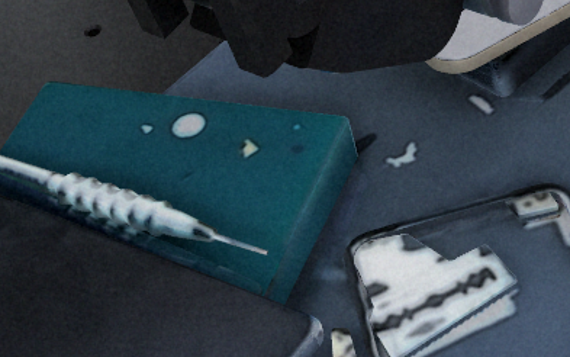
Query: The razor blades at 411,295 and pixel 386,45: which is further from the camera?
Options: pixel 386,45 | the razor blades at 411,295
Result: the razor blades at 411,295
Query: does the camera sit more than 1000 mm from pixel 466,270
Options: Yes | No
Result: No
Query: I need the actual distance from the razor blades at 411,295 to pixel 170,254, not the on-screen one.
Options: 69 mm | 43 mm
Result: 69 mm
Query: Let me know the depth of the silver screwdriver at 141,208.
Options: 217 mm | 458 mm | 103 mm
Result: 458 mm
